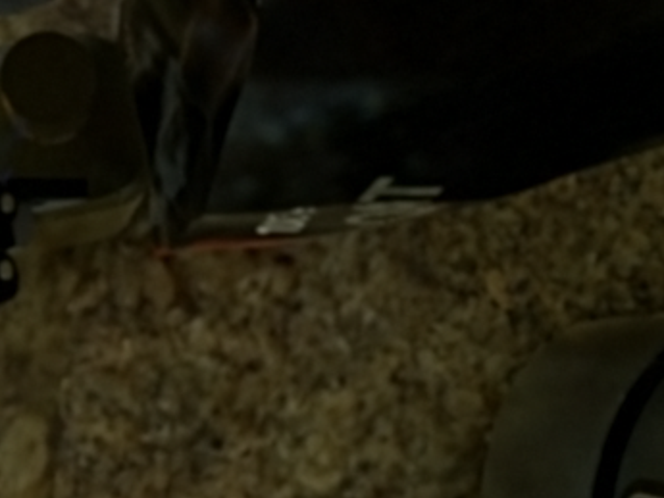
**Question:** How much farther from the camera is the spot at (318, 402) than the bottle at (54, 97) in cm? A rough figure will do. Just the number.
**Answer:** 32

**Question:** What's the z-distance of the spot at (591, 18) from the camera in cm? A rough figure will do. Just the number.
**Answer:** 54

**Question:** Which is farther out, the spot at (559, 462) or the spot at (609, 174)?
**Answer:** spot at (609, 174)

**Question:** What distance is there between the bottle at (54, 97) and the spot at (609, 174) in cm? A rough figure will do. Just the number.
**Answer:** 46

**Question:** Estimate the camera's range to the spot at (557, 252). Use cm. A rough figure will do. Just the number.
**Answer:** 78

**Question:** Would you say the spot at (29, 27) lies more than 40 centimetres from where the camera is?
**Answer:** Yep

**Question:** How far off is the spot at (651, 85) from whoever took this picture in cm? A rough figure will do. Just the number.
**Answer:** 57

